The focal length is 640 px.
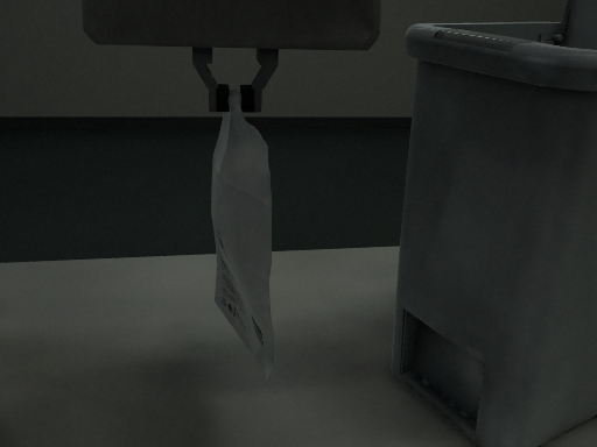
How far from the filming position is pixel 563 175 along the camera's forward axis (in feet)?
1.459

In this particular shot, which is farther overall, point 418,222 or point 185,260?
point 185,260

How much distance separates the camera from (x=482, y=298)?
515 millimetres

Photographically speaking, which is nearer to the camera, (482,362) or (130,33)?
(130,33)

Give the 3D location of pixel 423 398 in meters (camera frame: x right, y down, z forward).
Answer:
(0.119, 0.167, 0.608)

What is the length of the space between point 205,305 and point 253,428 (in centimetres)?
22.5

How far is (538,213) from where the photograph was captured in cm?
45.9

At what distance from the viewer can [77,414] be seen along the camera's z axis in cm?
56.9

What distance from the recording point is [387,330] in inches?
28.61

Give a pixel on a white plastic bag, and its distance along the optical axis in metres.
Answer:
[245,191], 0.427 metres

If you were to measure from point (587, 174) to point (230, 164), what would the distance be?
0.822ft

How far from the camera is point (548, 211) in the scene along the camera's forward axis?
456mm

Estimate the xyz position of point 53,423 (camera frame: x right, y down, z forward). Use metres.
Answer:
(-0.214, 0.174, 0.558)

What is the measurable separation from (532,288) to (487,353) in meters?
0.074

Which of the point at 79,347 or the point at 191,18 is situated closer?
the point at 191,18

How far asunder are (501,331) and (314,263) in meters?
0.400

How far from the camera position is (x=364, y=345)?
69.5 centimetres

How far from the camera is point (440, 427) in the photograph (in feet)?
1.887
